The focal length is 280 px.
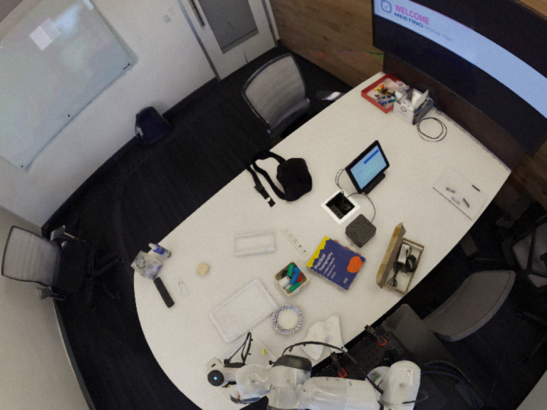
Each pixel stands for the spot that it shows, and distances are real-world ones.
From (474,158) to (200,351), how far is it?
196.0 centimetres

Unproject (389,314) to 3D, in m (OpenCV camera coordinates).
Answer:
(0.608, 0.574, 1.327)

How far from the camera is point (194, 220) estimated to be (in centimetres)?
169.0

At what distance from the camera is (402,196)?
1.454m

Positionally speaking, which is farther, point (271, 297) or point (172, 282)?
point (172, 282)

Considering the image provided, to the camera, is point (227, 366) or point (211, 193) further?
point (211, 193)

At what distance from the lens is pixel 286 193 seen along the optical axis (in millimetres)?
1566

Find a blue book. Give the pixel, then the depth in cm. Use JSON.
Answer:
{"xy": [328, 256], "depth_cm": 137.1}

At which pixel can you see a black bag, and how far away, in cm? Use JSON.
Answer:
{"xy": [294, 179], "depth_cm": 158.6}

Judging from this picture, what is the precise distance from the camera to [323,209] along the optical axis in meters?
1.532

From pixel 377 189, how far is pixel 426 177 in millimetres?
318

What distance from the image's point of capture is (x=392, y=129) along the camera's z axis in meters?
1.647

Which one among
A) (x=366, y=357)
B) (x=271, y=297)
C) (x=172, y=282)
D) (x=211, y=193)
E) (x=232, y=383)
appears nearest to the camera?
(x=232, y=383)

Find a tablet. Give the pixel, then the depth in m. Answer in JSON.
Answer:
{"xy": [374, 156], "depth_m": 1.435}

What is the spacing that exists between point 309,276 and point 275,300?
8.26 inches

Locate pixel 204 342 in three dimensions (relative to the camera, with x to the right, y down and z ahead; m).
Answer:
(-0.370, 0.735, 1.357)

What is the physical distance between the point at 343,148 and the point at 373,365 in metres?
1.216

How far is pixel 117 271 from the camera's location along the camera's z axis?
2542 millimetres

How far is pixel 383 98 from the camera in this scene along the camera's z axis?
1747 mm

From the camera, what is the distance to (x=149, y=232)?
8.680 feet

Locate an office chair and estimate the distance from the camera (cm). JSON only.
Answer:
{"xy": [72, 276], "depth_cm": 199.3}
